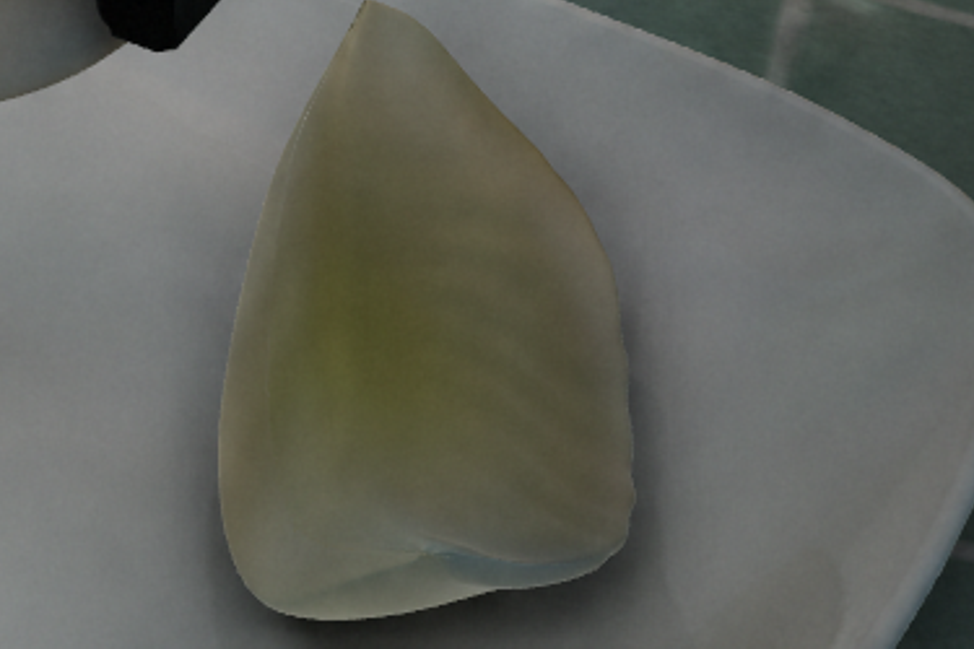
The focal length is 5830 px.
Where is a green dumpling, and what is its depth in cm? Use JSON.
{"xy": [357, 338], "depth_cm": 47.3}
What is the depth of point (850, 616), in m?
0.462
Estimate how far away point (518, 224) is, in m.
0.496
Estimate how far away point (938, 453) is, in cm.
47.4
